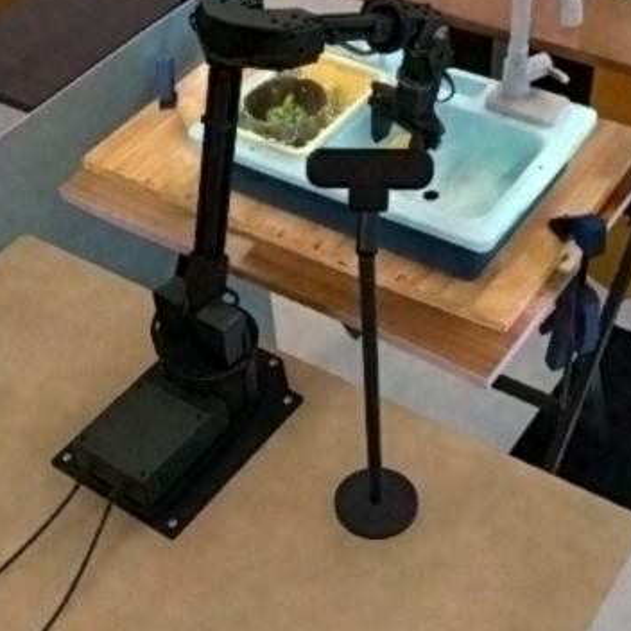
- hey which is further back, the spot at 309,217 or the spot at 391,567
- the spot at 309,217
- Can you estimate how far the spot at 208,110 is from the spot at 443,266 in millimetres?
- 351 mm
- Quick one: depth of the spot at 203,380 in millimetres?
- 993 mm
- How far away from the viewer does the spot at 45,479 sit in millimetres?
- 1017 mm
